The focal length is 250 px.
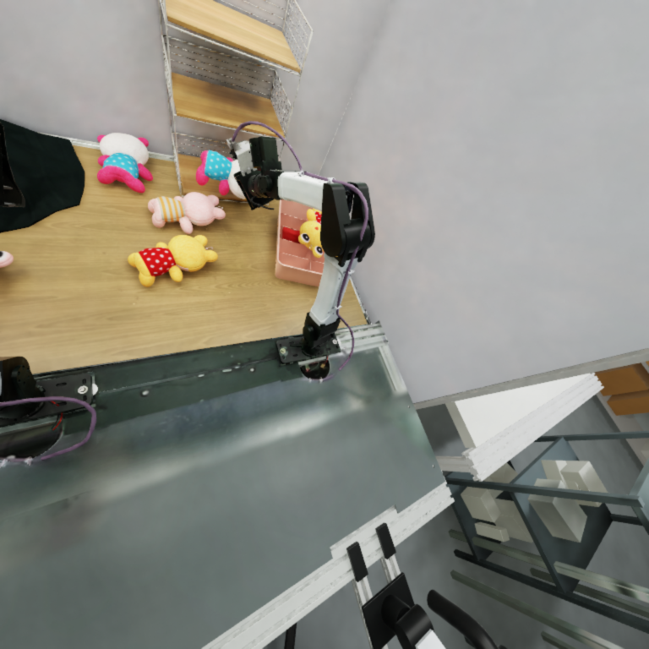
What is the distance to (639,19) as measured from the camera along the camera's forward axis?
0.369 meters

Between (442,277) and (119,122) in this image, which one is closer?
(442,277)

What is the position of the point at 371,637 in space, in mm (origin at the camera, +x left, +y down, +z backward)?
(-102, 678, -548)

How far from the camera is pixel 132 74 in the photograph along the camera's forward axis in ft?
2.270

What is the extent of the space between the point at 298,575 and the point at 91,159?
4.089ft

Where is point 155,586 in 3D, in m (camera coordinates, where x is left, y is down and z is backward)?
(0.306, 0.474, -0.460)

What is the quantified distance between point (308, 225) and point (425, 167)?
0.364 m

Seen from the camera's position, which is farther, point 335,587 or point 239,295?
point 239,295

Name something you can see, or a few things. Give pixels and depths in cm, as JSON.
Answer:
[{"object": "pink stuffed toy", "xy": [200, 214], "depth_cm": 76.2}, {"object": "wooden shelf", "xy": [192, 99], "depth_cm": 68.3}, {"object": "yellow stuffed toy", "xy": [160, 259], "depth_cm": 65.5}]

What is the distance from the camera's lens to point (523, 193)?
516 millimetres

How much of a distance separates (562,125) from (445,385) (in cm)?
61.0

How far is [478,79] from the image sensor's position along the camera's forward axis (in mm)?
556

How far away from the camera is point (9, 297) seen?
55.1cm

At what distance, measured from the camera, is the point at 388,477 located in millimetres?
716

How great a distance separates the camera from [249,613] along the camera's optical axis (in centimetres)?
49.3

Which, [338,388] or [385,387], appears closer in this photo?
[338,388]

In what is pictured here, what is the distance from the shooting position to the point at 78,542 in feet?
1.460

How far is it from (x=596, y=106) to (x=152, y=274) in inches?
37.33
